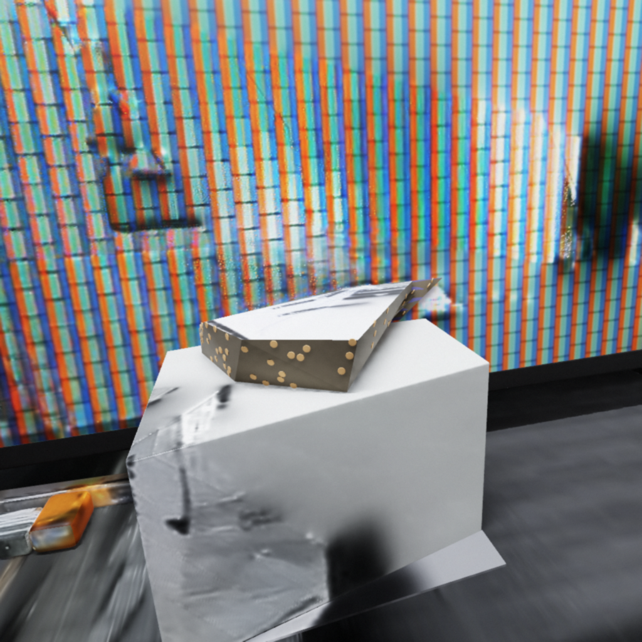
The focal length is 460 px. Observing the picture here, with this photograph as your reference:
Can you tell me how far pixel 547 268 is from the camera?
0.925 metres

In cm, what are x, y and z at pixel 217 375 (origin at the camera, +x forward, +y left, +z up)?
(66.5, 14.9, -7.8)

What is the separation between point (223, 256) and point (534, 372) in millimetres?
676

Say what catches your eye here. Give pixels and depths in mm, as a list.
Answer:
- carton (273, 347): 574 mm

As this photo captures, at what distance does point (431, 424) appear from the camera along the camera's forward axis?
63.1 centimetres

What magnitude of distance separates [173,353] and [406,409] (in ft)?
1.301

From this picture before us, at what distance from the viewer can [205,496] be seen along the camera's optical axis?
508 millimetres

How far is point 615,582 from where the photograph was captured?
24.79 inches

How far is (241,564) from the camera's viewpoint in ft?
1.801

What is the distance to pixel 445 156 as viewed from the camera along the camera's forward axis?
0.832 m

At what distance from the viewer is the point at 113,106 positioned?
70.4 cm

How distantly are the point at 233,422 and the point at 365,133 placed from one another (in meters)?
0.544

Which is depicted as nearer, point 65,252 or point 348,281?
point 65,252

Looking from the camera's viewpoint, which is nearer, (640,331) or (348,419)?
(348,419)

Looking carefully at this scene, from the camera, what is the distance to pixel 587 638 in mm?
556

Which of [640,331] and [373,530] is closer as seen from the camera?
[373,530]

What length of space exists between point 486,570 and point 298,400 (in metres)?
0.378

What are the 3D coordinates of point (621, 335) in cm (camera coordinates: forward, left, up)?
(99.8, -65.2, -3.1)
